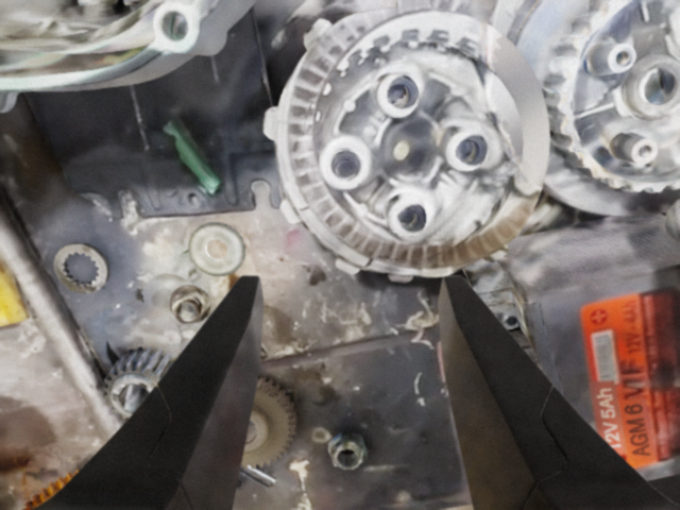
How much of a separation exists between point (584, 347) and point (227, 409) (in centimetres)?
17.3

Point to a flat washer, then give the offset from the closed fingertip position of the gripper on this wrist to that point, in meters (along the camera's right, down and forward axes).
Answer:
(234,265), offset (-0.057, -0.003, 0.158)

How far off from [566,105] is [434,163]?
0.194 feet

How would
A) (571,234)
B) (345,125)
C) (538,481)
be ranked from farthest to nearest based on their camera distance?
(571,234) > (345,125) > (538,481)

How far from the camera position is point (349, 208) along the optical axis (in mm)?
242

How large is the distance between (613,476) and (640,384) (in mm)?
175

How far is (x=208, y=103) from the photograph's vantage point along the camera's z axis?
24.4 centimetres

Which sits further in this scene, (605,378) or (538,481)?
(605,378)

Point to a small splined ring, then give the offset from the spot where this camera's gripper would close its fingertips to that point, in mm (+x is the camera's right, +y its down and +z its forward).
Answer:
(91, 251), offset (-129, -10, 156)

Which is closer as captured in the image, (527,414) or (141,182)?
(527,414)

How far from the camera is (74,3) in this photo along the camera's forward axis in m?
0.187

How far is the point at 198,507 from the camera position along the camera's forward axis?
0.085 metres

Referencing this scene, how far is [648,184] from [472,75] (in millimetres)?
85

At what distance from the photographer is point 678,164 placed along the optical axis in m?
0.231

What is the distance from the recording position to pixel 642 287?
0.211m

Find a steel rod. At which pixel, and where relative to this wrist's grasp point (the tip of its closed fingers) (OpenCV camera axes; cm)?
[91,385], offset (-13.8, 6.3, 17.6)

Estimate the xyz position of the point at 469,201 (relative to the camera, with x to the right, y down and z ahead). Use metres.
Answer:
(0.057, -0.024, 0.241)

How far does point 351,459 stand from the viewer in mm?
319

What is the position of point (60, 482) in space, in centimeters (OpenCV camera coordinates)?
(-15.3, 12.4, 29.8)

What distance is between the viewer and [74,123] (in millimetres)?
249

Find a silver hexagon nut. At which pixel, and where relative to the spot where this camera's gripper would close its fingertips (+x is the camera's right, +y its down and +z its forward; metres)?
(346,443), offset (0.001, 0.099, 0.188)

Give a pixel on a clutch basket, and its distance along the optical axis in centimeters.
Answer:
(460, 137), 22.2 centimeters
